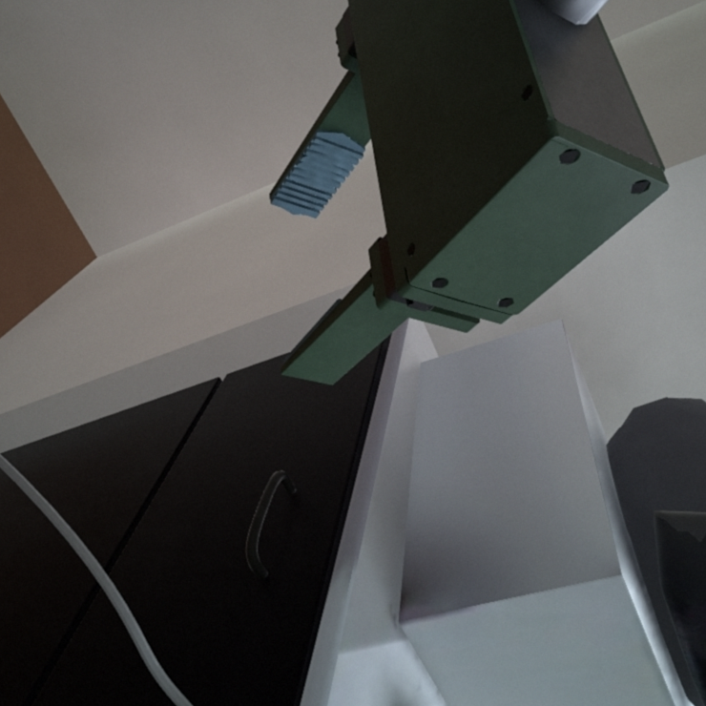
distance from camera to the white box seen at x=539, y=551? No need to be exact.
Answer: ~47cm
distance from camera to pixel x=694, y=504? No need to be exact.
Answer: ~55cm
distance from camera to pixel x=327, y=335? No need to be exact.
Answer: ~30cm
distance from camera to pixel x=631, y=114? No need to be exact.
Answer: ~23cm
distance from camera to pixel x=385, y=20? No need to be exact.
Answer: ~29cm
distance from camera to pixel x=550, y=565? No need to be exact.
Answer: ~46cm
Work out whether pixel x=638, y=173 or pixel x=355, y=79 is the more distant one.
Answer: pixel x=355, y=79
